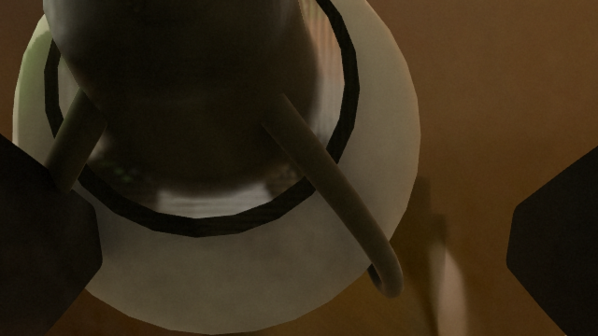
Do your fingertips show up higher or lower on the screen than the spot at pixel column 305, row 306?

higher

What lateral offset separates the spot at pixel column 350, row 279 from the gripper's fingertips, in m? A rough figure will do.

right by 0.01 m

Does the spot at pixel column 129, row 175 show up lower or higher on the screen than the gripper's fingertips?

higher

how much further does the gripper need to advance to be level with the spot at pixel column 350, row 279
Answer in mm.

21 mm

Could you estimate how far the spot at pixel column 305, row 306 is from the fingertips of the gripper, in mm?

32 mm

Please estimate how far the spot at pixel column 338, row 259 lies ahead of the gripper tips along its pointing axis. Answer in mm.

11 mm

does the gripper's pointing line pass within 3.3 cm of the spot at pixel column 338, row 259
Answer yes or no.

yes

